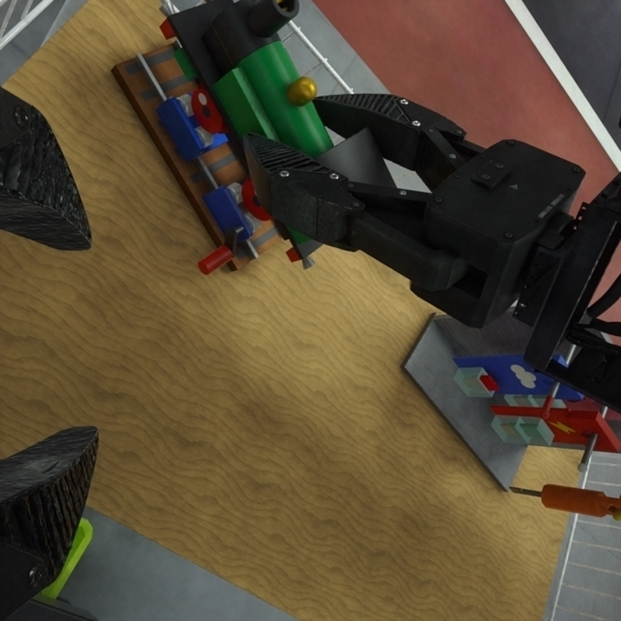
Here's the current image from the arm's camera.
**Could you estimate how far the blue toy chassis at column 201, row 139 is from the camera? Answer in metres. Round it.**
0.38 m

**How far is the screwdriver at column 599, row 506 from where the picture was taken? Answer in metres. Round it.**
0.47 m

**In terms of depth, which comes first from the camera: the rack at column 565, row 562 or the red panel at column 516, row 422?**
the red panel

